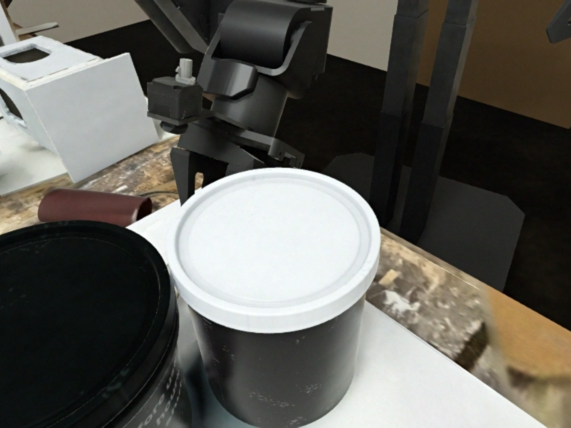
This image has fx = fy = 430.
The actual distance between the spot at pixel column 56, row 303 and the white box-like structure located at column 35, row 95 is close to 34.4cm.
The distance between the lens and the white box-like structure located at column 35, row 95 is 46.1cm.
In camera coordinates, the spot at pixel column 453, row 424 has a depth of 26.7cm.
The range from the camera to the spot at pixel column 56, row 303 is 20.1cm.
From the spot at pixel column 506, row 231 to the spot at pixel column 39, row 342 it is 120.7cm.
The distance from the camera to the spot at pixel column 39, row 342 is 18.5cm.
